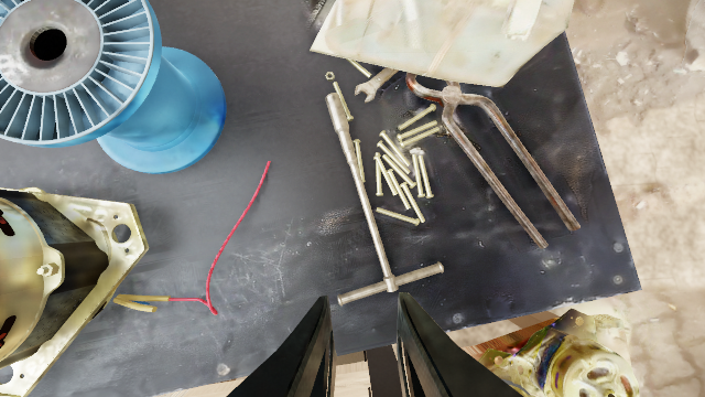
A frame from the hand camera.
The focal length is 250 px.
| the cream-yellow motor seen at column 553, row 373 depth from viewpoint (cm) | 39.0 |
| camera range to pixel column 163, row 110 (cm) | 19.9 |
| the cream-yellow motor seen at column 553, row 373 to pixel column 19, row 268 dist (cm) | 61.3 |
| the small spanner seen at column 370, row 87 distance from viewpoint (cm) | 24.7 |
